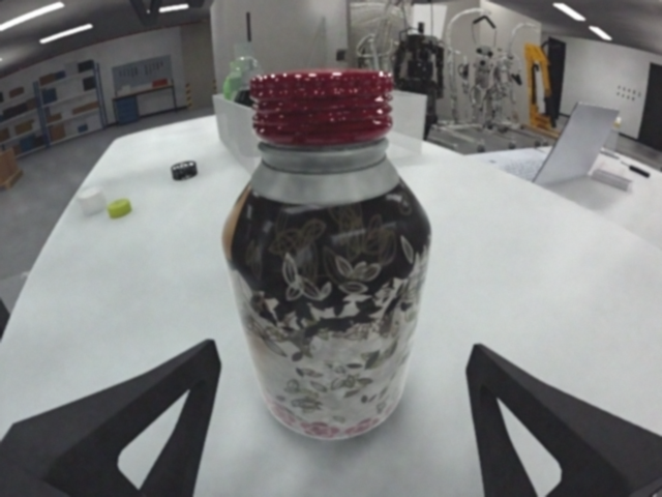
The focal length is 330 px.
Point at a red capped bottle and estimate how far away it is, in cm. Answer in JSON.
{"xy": [316, 230], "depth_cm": 7.6}
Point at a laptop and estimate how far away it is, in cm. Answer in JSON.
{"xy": [572, 151], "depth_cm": 63.0}
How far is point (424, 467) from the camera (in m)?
0.111
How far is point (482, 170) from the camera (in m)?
0.426
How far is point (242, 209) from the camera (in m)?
0.087
